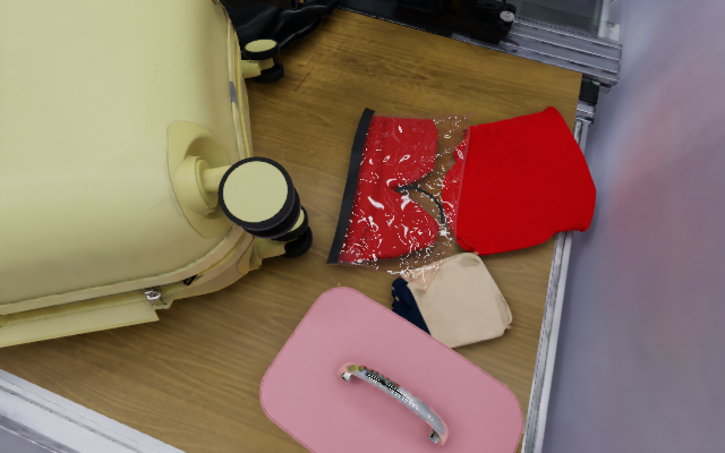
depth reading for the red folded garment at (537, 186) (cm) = 51
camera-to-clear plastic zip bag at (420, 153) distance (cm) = 50
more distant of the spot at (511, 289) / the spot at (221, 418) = spot at (511, 289)
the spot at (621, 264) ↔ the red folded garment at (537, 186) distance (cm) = 14
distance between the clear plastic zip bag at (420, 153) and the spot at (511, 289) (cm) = 21
